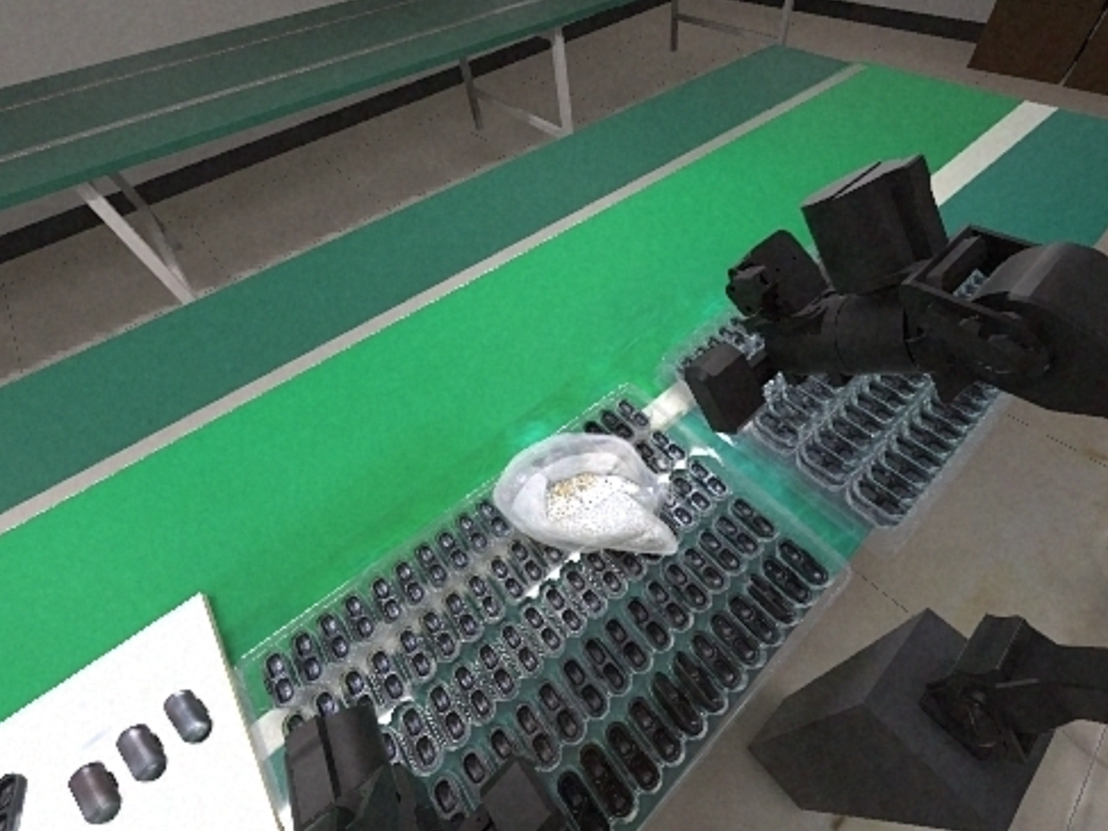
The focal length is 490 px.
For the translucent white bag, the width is 21 centimetres.
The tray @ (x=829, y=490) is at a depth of 62 centimetres.
